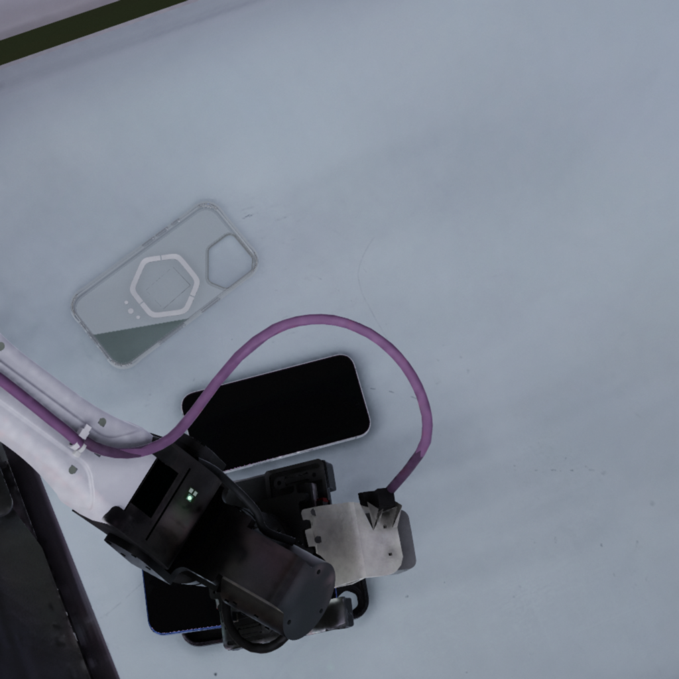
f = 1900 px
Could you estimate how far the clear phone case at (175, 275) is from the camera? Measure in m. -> 1.57 m
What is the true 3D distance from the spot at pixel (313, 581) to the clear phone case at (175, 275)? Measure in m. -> 0.41 m
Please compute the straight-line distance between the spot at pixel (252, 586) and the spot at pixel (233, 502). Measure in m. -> 0.19 m
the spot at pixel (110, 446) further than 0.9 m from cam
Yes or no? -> Yes
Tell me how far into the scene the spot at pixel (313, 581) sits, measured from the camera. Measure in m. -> 1.25 m
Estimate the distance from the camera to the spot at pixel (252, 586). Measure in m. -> 1.22 m
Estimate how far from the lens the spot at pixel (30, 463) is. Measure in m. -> 1.19 m
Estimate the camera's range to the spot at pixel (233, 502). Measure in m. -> 1.41 m
